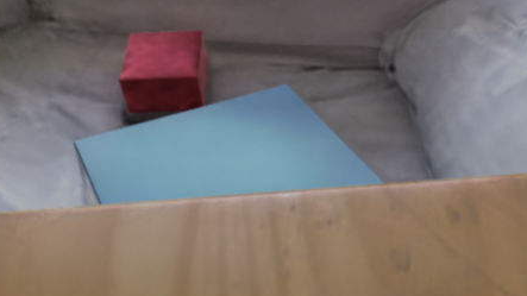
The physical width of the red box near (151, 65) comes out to 5.6 in.
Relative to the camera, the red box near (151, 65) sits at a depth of 45.3 in.
